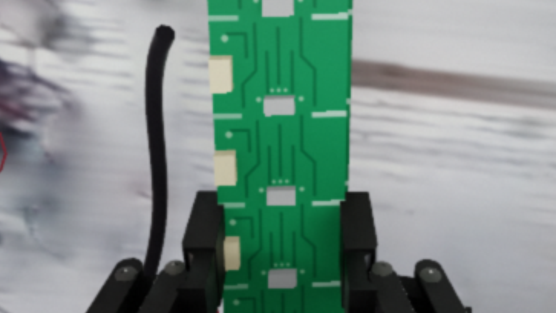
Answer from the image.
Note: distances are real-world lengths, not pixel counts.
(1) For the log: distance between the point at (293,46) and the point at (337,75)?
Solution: It comes to 12 mm.
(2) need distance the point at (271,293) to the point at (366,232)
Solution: Around 34 mm.
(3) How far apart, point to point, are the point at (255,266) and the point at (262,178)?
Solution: That's roughly 24 mm.
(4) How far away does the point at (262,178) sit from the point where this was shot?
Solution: Depth: 157 mm.
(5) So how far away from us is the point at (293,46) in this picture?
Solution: The depth is 145 mm.
